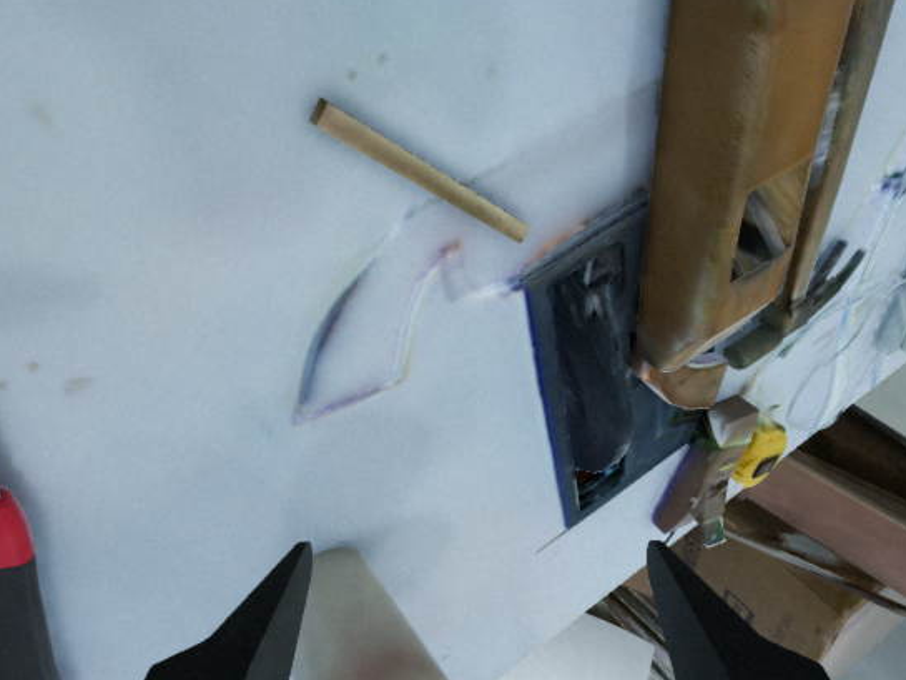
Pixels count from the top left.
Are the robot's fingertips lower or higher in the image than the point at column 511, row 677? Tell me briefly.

The robot's fingertips are higher in the image.

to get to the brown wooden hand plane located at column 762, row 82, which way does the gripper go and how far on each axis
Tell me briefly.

It's 110 millimeters right, 78 millimeters up and 176 millimeters forward.

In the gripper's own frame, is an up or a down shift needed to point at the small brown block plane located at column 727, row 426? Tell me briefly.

The gripper should go down.

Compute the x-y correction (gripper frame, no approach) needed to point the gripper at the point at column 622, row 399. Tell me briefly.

Move the gripper 85 millimeters right and 83 millimeters down.

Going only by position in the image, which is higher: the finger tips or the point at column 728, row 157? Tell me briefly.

The point at column 728, row 157 is higher in the image.

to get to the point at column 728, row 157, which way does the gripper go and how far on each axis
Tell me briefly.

It's 107 millimeters right, 50 millimeters up and 189 millimeters forward.

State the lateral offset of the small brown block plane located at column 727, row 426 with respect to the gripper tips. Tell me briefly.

195 millimeters right, roughly.

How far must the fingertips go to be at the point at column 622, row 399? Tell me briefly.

261 millimeters in a straight line.

